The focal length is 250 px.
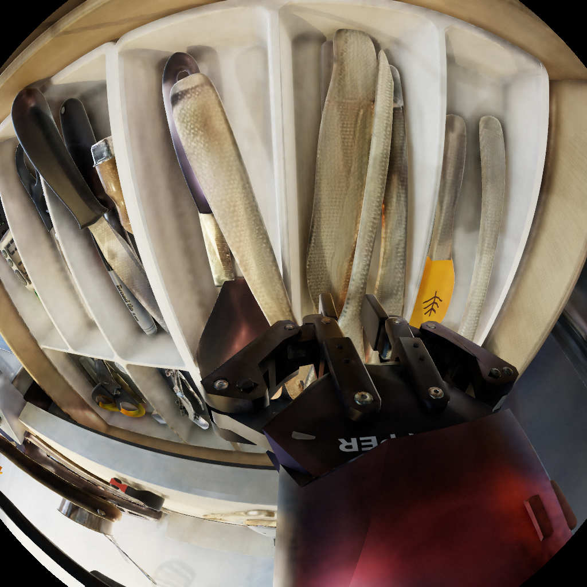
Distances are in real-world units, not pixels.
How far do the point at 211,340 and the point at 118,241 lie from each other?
0.391ft

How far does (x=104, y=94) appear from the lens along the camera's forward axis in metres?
0.119

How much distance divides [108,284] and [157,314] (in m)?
0.062

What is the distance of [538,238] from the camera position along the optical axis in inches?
5.62

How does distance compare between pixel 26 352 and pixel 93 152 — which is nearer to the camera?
pixel 93 152

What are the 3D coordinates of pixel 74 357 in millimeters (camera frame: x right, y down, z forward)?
(-351, 103, 294)

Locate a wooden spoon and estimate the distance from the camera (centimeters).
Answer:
(374,182), 13.9 centimeters

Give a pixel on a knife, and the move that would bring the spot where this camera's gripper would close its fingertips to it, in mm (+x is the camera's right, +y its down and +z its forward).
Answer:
(78,201), offset (-195, -78, -38)

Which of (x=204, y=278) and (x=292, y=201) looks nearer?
(x=292, y=201)

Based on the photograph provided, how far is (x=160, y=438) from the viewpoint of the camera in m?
0.357

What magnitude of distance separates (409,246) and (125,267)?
23.0 cm

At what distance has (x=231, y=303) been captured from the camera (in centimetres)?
21.5

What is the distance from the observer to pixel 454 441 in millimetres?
35

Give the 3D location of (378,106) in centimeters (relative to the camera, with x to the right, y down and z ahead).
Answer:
(5.2, -11.3, 12.0)

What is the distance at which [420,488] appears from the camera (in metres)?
0.028

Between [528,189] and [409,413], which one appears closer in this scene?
[409,413]

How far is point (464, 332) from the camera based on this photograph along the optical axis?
18.8 centimetres

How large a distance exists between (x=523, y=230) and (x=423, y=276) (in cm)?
9.7

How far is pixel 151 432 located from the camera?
0.363 m
